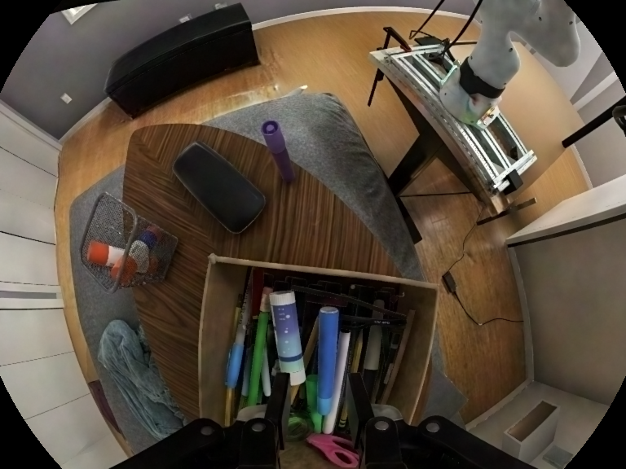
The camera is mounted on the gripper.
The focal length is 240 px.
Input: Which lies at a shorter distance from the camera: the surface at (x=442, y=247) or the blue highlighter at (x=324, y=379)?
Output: blue highlighter at (x=324, y=379)
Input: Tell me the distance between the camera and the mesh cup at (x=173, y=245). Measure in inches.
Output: 11.7
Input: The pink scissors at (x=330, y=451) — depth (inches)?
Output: 7.4
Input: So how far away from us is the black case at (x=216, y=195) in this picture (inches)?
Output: 10.7
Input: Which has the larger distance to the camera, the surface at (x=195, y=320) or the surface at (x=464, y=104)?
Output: surface at (x=464, y=104)
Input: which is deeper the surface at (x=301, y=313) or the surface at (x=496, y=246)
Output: surface at (x=496, y=246)
